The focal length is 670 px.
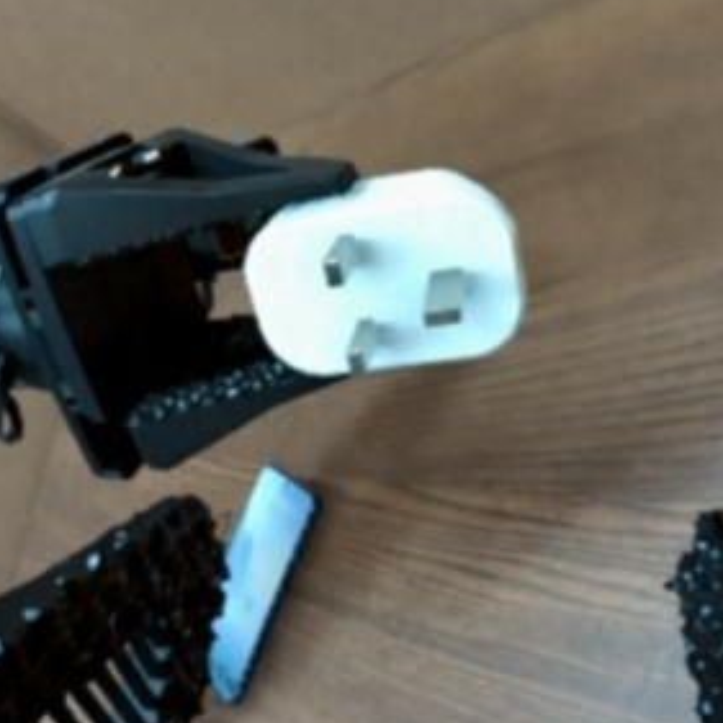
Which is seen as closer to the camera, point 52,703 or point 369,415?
point 52,703

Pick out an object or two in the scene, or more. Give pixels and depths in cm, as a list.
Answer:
- white charger plug (446,253): 15.4 cm

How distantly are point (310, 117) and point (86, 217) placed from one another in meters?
0.572

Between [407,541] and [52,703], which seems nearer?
[52,703]

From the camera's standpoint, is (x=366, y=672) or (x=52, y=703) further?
(x=366, y=672)

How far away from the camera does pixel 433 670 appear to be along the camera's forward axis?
0.997ft

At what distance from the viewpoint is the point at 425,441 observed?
369 millimetres

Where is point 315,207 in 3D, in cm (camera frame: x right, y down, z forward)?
(-1.2, -3.8, 16.3)

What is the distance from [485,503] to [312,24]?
453 mm

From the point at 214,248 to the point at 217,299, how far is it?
42.0 centimetres

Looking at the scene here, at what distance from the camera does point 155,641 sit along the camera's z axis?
8.8cm

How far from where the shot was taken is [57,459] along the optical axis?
35.27 inches

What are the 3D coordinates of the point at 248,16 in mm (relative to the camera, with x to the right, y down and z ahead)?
(-117, -318, 565)

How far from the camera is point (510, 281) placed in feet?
0.507

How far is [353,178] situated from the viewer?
0.169 meters

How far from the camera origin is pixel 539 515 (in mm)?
295

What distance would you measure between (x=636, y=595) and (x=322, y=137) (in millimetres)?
531

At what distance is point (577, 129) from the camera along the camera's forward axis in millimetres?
374
